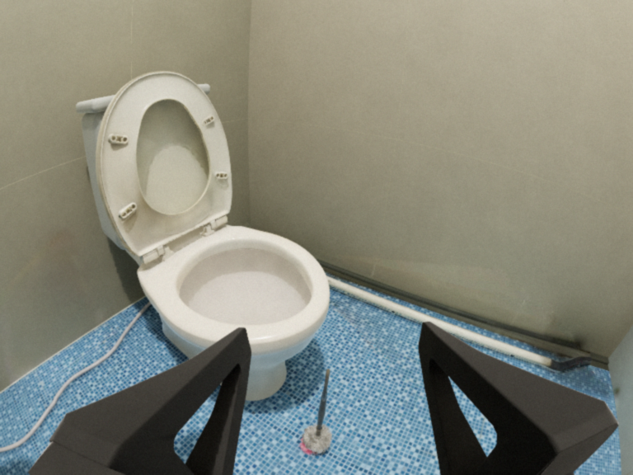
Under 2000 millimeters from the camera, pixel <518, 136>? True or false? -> True.
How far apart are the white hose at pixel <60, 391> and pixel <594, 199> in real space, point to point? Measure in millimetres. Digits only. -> 1809
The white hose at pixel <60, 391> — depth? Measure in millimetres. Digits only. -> 607
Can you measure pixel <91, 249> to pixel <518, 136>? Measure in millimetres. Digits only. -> 1439
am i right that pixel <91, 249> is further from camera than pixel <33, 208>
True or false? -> True.
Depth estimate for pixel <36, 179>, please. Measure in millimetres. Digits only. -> 585
